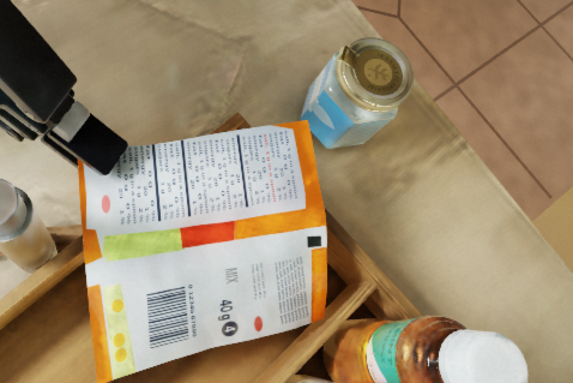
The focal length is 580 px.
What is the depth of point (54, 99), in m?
0.270
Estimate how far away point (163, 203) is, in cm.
31.2
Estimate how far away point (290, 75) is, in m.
0.451
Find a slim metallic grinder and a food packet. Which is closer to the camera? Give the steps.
Slim metallic grinder: pixel (16, 232), depth ≈ 25.1 cm
Food packet: pixel (195, 255), depth ≈ 31.1 cm
Depths: 25.1 < 31.1
Closer: slim metallic grinder
